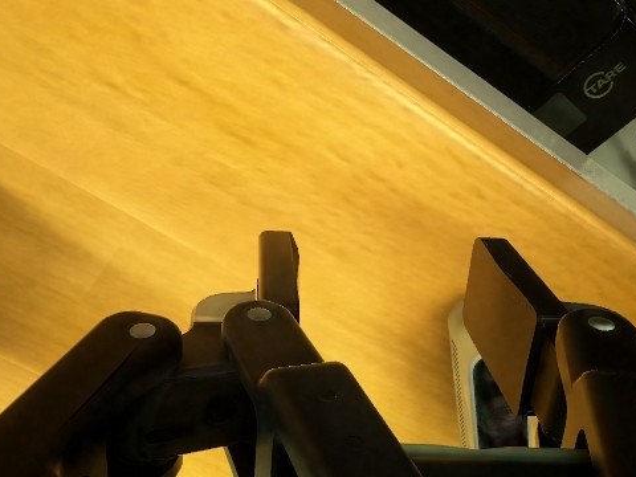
* **jaw alignment to the spot at pixel (606,64):** 5.1 in right / 0.6 in up
* **wrist-cam vertical offset from the gripper axis to the spot at pixel (316,146):** 0.5 in up
* **the spot at pixel (147,62) distance (gripper tips):** 3.4 in
